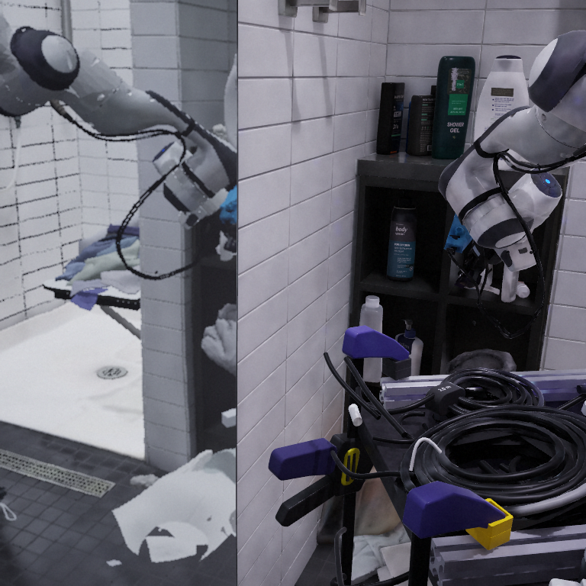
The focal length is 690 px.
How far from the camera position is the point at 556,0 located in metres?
1.50

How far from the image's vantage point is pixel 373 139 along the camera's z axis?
1.68m

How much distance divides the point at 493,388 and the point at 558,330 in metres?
0.83

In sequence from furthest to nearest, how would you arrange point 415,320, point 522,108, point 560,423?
point 415,320
point 522,108
point 560,423

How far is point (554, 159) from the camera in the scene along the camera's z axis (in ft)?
3.48

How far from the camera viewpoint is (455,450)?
0.62m

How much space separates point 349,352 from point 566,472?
23.7cm

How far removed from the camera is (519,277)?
168.3cm

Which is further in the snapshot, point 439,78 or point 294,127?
point 439,78

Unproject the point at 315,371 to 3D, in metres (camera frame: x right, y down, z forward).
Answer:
(0.049, 0.170, 1.509)

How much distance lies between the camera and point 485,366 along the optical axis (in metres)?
1.59

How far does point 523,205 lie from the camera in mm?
1239

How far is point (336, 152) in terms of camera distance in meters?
1.44

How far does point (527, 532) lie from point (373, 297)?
1.15 metres

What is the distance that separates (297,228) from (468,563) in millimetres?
882

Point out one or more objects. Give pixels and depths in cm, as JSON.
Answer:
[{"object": "black bottle", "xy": [386, 117], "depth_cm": 163.1}, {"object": "body wash bottle", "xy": [402, 258], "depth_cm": 162.7}, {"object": "tall dark green bottle", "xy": [449, 133], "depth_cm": 157.9}]

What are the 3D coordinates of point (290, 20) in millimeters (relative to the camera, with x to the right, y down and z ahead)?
(-4, -446, 1132)

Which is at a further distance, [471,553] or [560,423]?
[560,423]
